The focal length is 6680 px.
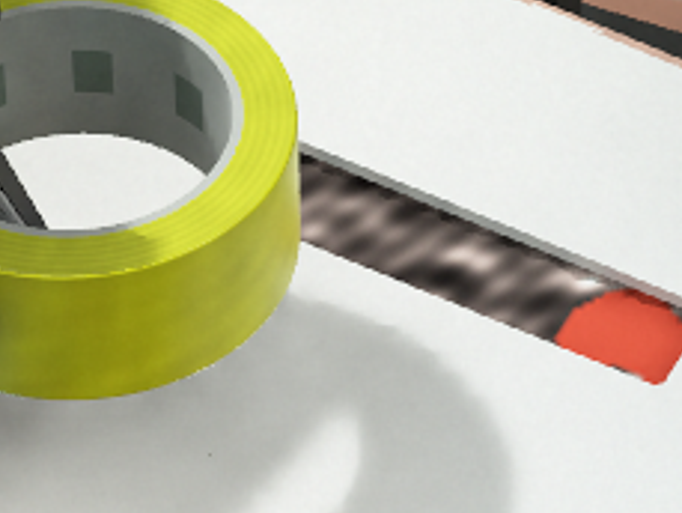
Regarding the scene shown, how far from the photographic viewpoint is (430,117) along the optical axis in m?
1.770

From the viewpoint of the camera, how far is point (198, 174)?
1.745 meters

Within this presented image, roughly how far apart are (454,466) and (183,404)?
7.0 cm

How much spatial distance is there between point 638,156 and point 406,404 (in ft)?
0.380

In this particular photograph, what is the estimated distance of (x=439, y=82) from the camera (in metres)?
1.780

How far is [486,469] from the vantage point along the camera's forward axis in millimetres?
1682

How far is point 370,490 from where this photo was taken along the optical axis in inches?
65.83

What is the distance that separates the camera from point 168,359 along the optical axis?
5.253 feet

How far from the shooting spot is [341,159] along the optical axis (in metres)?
1.756

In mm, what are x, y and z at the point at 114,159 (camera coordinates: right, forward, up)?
(-59, 1746, 25)

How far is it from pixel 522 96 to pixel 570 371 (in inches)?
3.98

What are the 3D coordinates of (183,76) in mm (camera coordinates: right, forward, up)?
(-39, 1643, 44)

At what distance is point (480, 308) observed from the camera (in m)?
1.733

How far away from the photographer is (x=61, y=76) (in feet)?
5.435

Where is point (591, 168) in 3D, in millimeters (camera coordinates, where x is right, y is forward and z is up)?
(66, 1763, 23)
